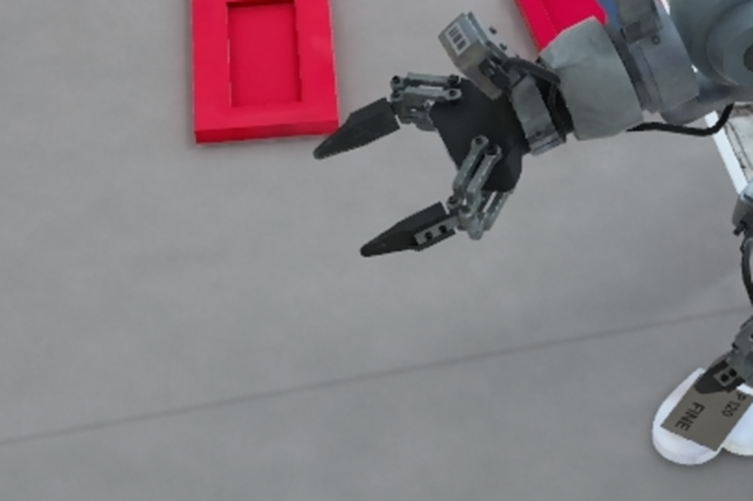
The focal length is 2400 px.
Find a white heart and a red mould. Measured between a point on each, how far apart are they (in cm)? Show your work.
White heart: pixel (748, 435), depth: about 163.0 cm
Red mould: pixel (283, 45), depth: about 191.2 cm
Offset in the image plane: about 46.9 cm
Depth offset = 191.2 - 163.0 = 28.2 cm
Straight-line distance = sqrt(offset in the image plane^2 + depth offset^2) = sqrt(46.9^2 + 28.2^2) = 54.7 cm
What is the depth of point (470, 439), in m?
1.639
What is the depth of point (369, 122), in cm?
158.5
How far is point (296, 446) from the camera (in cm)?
163.4
